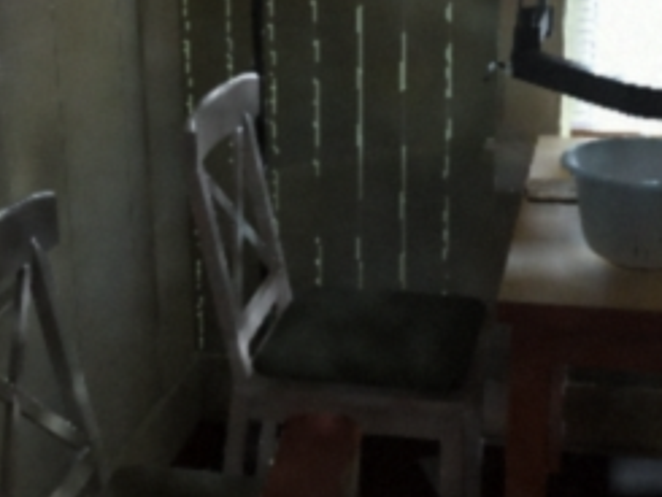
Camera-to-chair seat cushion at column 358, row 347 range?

~2.41 m

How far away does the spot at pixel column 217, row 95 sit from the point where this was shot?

~2.44 m

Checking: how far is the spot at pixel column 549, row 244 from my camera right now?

~2.18 m

